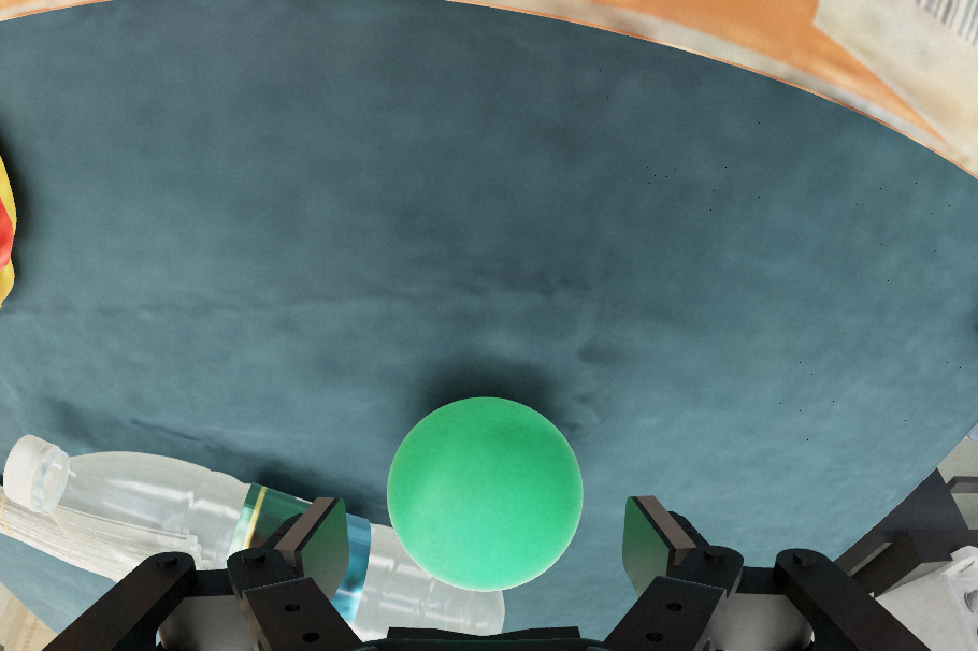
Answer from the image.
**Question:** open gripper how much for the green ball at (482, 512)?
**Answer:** Something like 5.8 centimetres.

